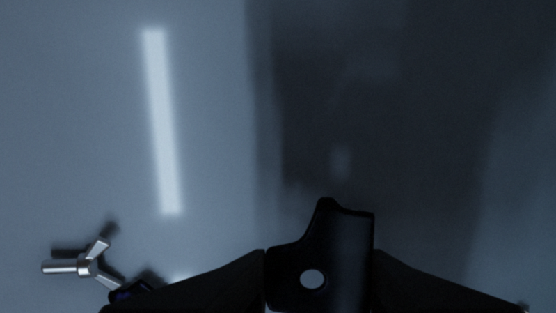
Are the gripper fingertips closer than 4 cm to the silver wing screw @ (86,269)? Reply YES or NO.
=> NO
